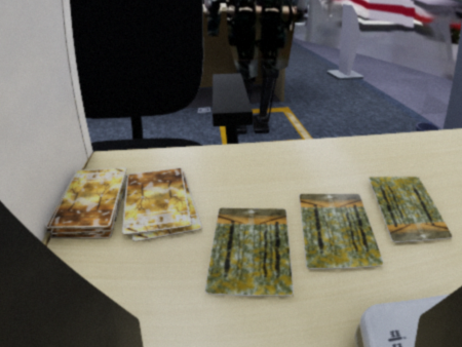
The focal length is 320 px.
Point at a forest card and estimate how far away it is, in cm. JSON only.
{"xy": [241, 255], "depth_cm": 20.7}
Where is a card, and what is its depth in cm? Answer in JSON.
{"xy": [340, 237], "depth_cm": 22.4}
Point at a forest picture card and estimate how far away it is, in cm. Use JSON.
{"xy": [412, 204], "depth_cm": 25.5}
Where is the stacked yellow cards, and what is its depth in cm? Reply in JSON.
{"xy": [147, 211], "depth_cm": 23.9}
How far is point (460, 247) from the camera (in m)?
0.208
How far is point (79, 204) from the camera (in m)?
0.230
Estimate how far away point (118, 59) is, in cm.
81.4
